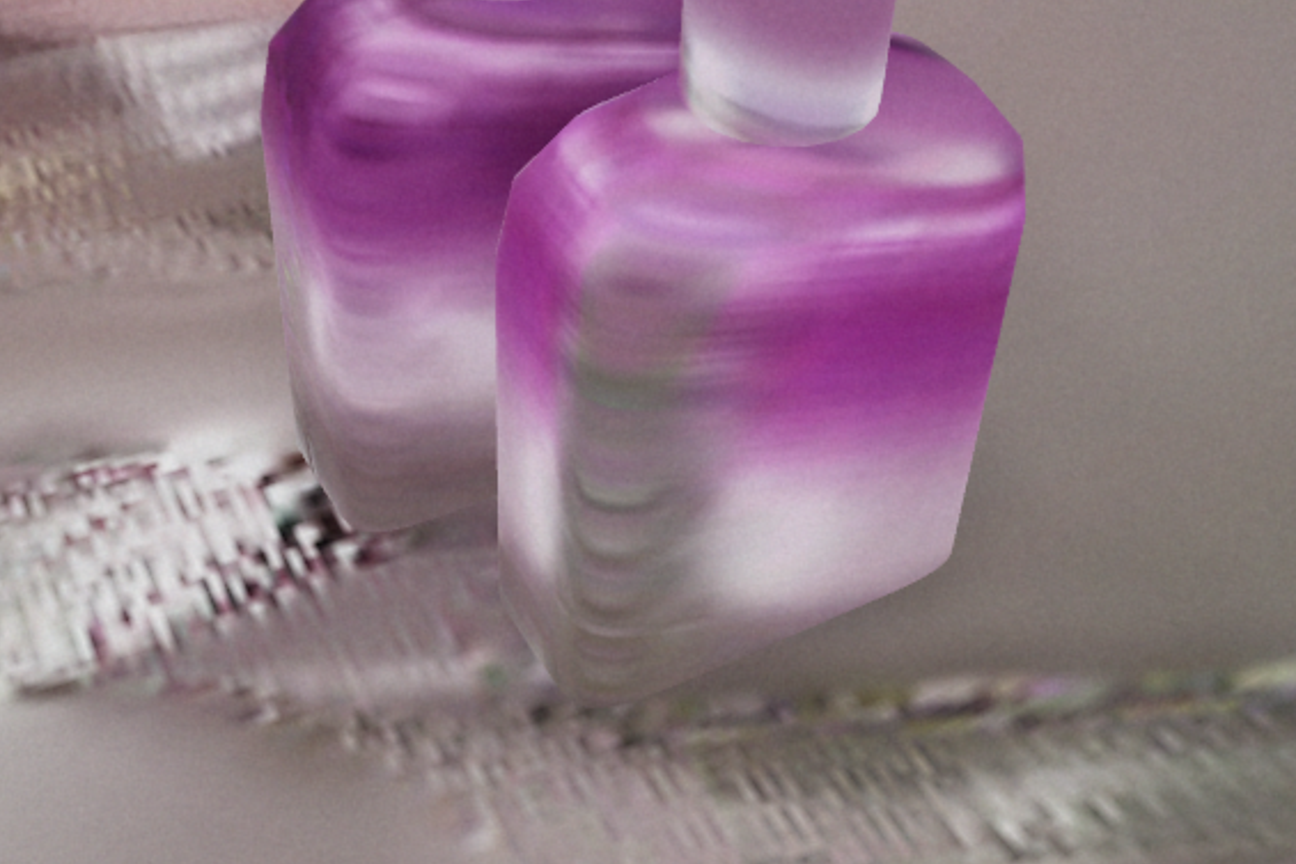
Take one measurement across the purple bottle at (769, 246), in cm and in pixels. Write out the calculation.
True span ≈ 6.0 cm
Edges: (498, 246), (1017, 246)
Apparent span = 1017 - 498 = 519 px
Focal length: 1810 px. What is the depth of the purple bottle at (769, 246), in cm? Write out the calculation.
Depth = focal length · true span / apparent span = 1810 · 6.0 / 519 = 20.9 cm
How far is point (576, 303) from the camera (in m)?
0.189
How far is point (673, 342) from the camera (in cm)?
19.0
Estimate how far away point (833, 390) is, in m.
0.208
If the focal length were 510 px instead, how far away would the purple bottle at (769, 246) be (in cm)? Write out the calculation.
Depth = focal length · true span / apparent span = 510 · 6.0 / 519 = 5.9 cm
